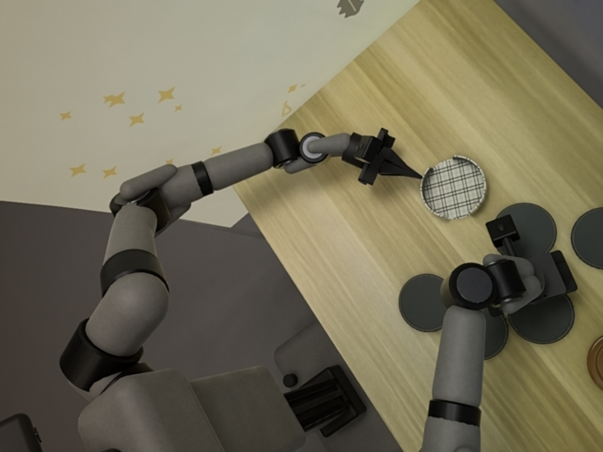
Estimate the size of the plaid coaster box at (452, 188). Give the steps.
Actual span ≈ 11.6 cm
Endpoints: (424, 203), (483, 174)
Span in pixels = sqrt((483 - 424)^2 + (203 - 174)^2) = 66 px
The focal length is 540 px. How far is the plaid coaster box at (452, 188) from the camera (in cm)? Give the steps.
Distance = focal length * actual span / span in pixels = 540 * 11.6 / 66 = 94.9 cm
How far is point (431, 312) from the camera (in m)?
0.99
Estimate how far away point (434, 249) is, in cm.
100.8
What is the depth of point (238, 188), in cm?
120.5
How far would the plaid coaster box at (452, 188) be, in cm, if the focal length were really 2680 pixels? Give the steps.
Distance = focal length * actual span / span in pixels = 2680 * 11.6 / 66 = 471.0 cm
